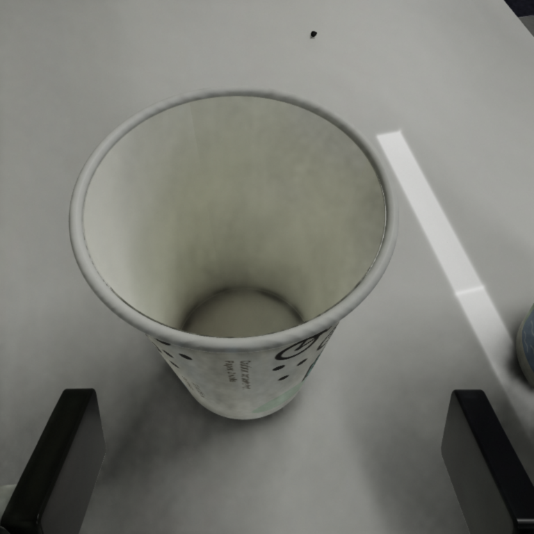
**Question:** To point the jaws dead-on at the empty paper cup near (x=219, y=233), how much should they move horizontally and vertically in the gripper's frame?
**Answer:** 2.1 centimetres left and 0.4 centimetres up

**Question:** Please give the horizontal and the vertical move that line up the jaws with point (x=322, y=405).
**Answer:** 2.2 centimetres right and 6.7 centimetres down

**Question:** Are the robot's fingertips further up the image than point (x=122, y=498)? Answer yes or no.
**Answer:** yes

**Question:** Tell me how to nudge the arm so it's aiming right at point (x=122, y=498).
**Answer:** 5.8 centimetres left and 8.5 centimetres down

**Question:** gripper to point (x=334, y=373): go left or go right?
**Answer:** right

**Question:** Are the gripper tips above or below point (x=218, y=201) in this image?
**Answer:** below

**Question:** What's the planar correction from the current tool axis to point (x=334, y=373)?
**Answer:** 2.9 centimetres right and 6.0 centimetres down

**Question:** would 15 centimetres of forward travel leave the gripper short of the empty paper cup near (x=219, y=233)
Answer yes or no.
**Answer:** no

